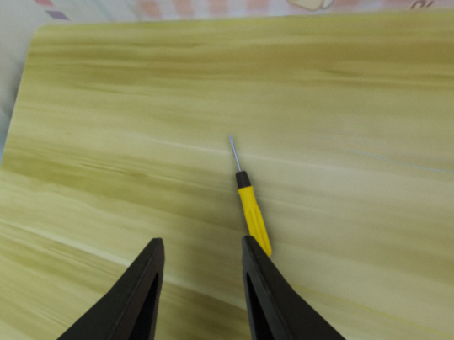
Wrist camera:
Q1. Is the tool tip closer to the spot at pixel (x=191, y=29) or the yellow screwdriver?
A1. the yellow screwdriver

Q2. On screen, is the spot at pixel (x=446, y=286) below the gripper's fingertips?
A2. yes

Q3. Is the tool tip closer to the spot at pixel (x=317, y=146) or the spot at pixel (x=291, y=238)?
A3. the spot at pixel (x=291, y=238)

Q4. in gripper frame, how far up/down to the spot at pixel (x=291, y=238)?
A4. down: 8.9 cm

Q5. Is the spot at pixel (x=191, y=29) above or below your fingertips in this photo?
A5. above

